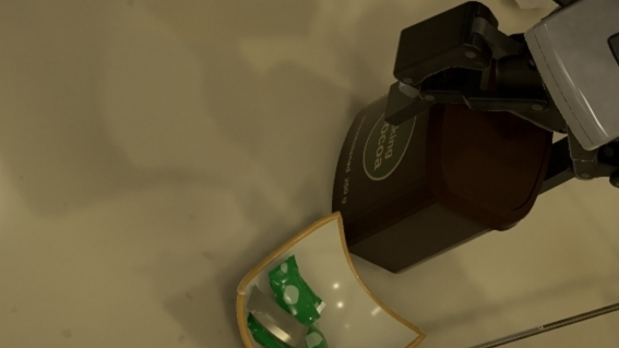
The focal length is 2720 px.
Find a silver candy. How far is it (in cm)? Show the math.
Location: (275, 318)
Edges: (249, 298), (304, 342)
Size in the image = √((304 - 249)² + (342 - 298)²) = 70 px
Actual size ≈ 3.8 cm
Distance from the camera = focal length × actual size / size in the image = 2720 × 3.8 / 70 = 147.7 cm
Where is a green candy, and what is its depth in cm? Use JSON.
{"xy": [290, 302], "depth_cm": 141.9}
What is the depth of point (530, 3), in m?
1.59
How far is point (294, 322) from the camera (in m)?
1.41
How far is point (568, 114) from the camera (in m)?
1.24
